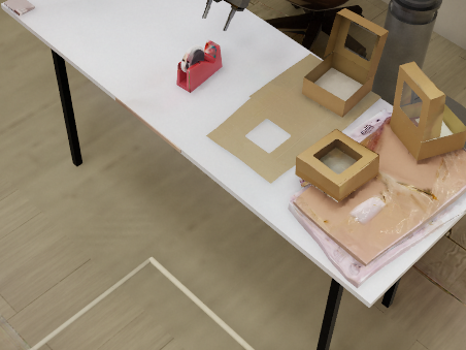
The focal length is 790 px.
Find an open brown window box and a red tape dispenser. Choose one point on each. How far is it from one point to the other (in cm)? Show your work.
Open brown window box: at (354, 32), depth ≈ 241.4 cm
Red tape dispenser: at (201, 68), depth ≈ 242.6 cm
Difference across the image ≈ 47.8 cm
Depth difference = 242.6 − 241.4 = 1.2 cm
Straight-line distance = √(difference across the image² + depth difference²) = √(47.8² + 1.2²) = 47.8 cm
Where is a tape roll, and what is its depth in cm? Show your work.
Location: (198, 56)
Opposite edges: (181, 64), (202, 49)
Size in pixels = √((202 − 181)² + (64 − 49)²) = 26 px
Physical size ≈ 8.1 cm
Depth = focal length × physical size ÷ size in pixels = 790 × 8.1 ÷ 26 = 246.1 cm
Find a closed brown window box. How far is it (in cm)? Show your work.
Location: (344, 163)
Opposite edges: (309, 146), (365, 182)
Size in pixels = √((365 − 309)² + (182 − 146)²) = 67 px
Physical size ≈ 17.9 cm
Depth = focal length × physical size ÷ size in pixels = 790 × 17.9 ÷ 67 = 211.1 cm
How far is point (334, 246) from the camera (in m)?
2.065
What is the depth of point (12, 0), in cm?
266.3
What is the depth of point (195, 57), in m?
2.391
